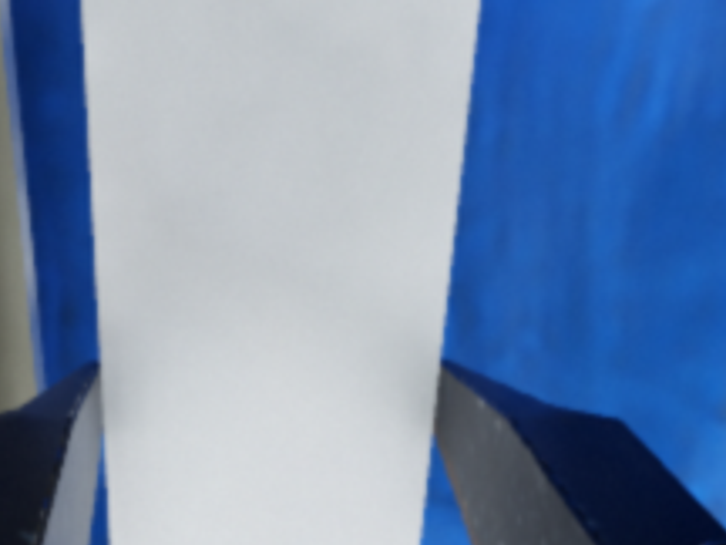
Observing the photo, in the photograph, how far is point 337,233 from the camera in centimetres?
12.0

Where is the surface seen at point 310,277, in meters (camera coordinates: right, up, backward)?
(-0.007, -0.001, -0.121)

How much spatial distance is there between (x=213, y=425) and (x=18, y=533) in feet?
0.17

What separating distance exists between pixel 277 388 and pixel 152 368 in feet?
0.06

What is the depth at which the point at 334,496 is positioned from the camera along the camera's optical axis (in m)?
0.13

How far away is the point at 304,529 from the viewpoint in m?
0.13

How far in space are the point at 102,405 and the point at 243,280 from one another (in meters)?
0.03

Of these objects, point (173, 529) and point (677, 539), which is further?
point (173, 529)

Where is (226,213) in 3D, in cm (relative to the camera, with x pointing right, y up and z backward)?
(-1.7, 0.7, -11.7)

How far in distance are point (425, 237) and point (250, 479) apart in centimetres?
4.1

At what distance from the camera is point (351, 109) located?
0.12 meters

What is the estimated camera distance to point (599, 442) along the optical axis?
3.88 inches

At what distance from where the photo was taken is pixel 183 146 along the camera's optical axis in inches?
4.46

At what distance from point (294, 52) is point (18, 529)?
0.07 meters

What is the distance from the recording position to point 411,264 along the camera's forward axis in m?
0.12

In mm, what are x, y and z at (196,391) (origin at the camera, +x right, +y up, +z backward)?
(-23, -16, -123)

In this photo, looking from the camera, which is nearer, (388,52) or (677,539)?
(677,539)

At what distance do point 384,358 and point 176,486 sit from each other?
0.03m

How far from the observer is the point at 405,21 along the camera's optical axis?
11.4cm

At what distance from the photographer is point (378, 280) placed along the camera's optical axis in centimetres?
12.3
